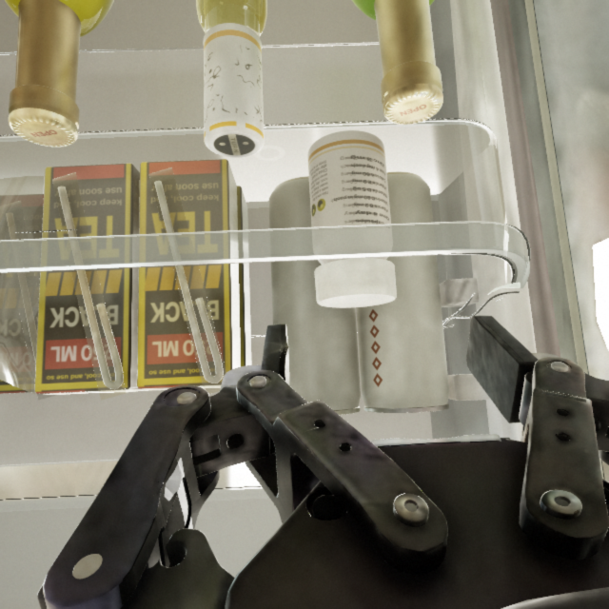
- For this image, determine the depth of the clear bottle at [224, 45].
- 20.8cm
- Distance, the yellow bottle at [44, 22] to the green bottle at [406, 51]?
- 17.2cm
- Where along the depth axis is the yellow bottle at [44, 22], counting from the camera?
- 21.1cm
- Is it the case that the point at [487, 425] is closer to the camera than the point at [216, 83]? Answer yes or no.
- no
- Is the green bottle at [406, 51] in excess of 8.9cm from the lens? Answer yes or no.
- yes
- Compute the depth of the point at [516, 454] in camera coordinates.
- 9.3cm
